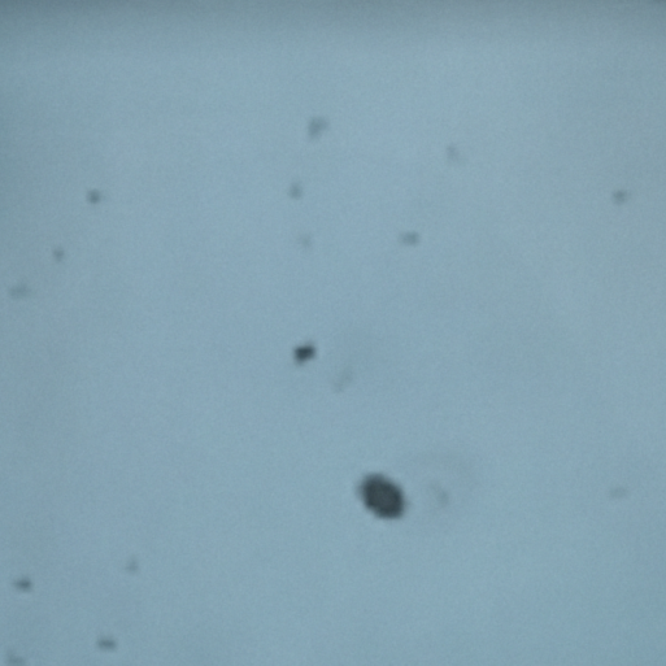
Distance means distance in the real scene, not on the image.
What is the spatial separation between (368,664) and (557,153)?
0.115 feet

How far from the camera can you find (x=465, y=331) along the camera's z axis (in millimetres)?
89

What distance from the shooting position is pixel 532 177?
0.087 metres

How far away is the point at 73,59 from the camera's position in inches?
3.40

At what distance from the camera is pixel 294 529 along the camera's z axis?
0.304 ft

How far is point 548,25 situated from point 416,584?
0.036m

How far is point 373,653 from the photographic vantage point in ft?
0.310

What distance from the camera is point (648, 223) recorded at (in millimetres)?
88

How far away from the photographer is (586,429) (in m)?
0.091

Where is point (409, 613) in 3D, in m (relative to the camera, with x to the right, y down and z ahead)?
(0.005, 0.018, 0.094)

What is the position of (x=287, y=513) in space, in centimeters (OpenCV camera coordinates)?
(-0.3, 1.2, 9.3)

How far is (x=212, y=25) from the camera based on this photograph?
0.086 metres

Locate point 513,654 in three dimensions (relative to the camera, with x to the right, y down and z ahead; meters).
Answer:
(0.012, 0.021, 0.094)

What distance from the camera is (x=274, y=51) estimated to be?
86 mm
